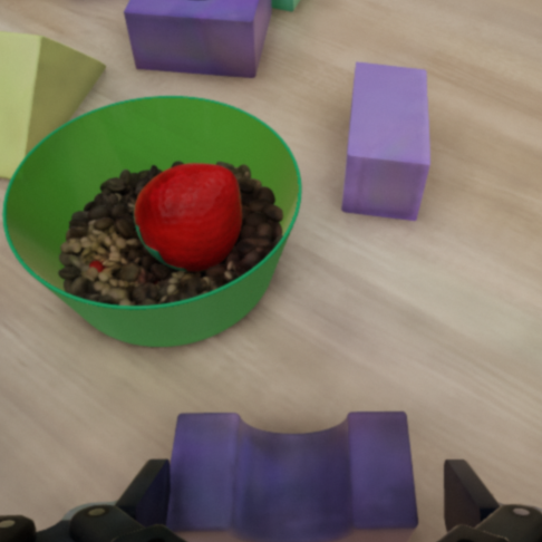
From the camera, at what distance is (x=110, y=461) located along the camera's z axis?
0.24 metres

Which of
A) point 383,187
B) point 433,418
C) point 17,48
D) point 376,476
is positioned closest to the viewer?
point 376,476

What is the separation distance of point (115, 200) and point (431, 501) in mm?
188

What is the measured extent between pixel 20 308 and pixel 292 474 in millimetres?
146

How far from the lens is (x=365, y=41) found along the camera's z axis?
0.40 meters

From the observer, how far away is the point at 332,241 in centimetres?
30.0

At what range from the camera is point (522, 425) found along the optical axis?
0.792 ft

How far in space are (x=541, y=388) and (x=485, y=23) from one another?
0.27m

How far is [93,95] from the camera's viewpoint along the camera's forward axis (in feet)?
1.22

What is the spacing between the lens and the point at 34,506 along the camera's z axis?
0.747 feet

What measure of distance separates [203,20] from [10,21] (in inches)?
6.04

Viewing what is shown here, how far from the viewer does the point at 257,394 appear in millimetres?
252

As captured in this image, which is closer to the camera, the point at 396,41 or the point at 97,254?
the point at 97,254

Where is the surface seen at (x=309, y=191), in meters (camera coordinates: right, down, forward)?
(0.020, -0.041, 0.321)

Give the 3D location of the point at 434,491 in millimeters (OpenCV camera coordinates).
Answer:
(60, 81, 227)

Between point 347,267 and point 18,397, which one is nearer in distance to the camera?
point 18,397

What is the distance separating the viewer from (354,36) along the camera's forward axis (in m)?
0.41

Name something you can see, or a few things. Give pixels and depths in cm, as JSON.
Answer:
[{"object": "red strawberry", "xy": [177, 211], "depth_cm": 24.8}, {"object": "small plain purple block", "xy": [404, 144], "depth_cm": 28.5}, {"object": "yellow triangular block", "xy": [15, 100], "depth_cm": 32.1}, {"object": "green bowl", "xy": [190, 123], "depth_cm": 29.7}]
